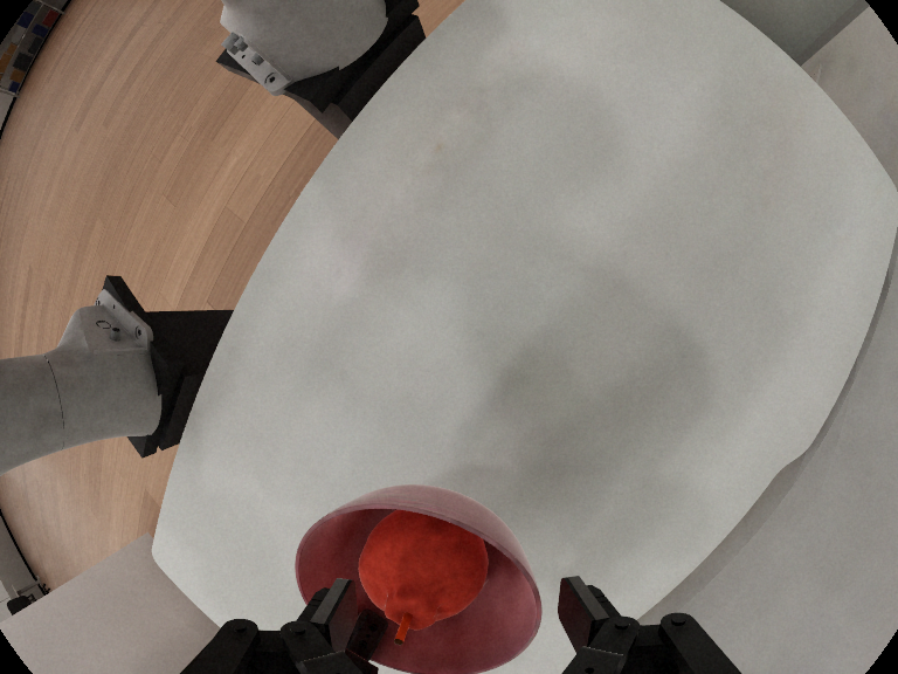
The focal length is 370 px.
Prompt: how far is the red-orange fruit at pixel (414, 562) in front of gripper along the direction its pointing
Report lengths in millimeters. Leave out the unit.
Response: 52

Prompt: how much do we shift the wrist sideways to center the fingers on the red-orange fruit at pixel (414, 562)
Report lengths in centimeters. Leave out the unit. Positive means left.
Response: +2.3

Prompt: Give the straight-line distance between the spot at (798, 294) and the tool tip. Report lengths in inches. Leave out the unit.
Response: 15.7

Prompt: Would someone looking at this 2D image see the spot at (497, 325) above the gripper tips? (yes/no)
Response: yes

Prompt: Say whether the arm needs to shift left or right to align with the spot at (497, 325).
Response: right

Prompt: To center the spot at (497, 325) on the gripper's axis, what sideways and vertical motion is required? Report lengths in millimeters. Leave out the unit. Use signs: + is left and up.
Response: (-37, +143)

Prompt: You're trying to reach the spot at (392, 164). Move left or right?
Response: left

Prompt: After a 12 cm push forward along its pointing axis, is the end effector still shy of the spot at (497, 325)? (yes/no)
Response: yes

